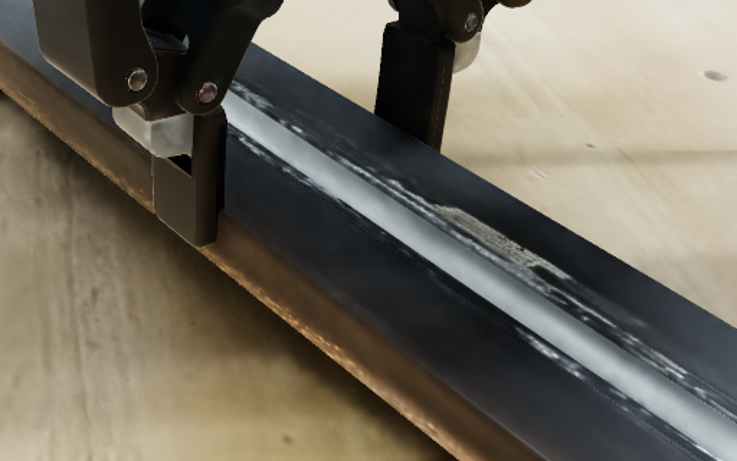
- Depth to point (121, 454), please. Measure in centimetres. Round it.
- Point (121, 454) sits 24 centimetres from the camera.
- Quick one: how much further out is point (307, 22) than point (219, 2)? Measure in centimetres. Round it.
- In this image, point (307, 22) is behind point (219, 2) by roughly 20 centimetres.
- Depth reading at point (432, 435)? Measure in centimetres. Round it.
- Point (432, 435) has a depth from the camera of 24 centimetres.
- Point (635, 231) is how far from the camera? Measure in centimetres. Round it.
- The range from the camera to point (635, 231) is 34 centimetres.
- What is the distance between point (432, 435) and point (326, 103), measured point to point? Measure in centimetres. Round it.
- Point (432, 435) and point (326, 103) are 12 centimetres apart.
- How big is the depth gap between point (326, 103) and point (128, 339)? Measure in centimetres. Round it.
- Point (326, 103) is more remote from the camera than point (128, 339) by 6 centimetres.
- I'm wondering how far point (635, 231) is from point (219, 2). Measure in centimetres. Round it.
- The real-world distance between point (219, 2) and point (635, 231) is approximately 15 centimetres.
